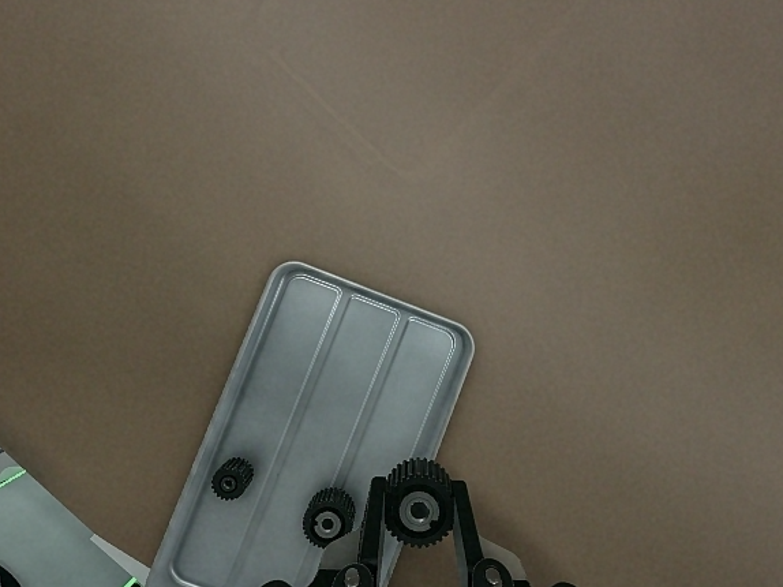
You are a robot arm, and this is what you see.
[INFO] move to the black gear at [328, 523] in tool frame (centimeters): left 5.8, down 6.2, forward 5.6
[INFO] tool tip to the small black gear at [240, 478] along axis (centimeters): 5.1
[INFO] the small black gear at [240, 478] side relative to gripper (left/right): left
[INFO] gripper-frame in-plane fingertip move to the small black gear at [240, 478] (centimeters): left 11.3, down 2.8
